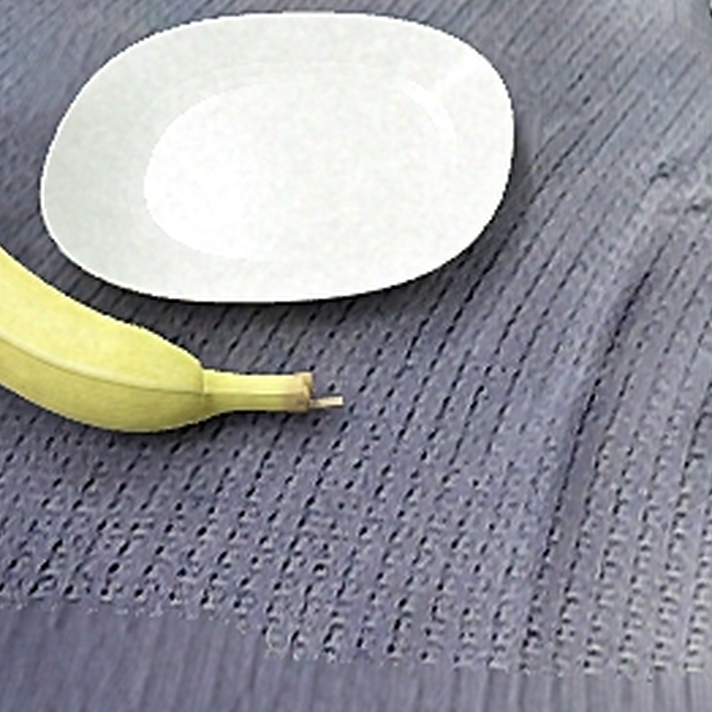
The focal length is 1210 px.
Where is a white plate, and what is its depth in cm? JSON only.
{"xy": [153, 178], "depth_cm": 53.9}
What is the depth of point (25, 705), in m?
0.389
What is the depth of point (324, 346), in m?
0.488
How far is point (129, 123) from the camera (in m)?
0.555
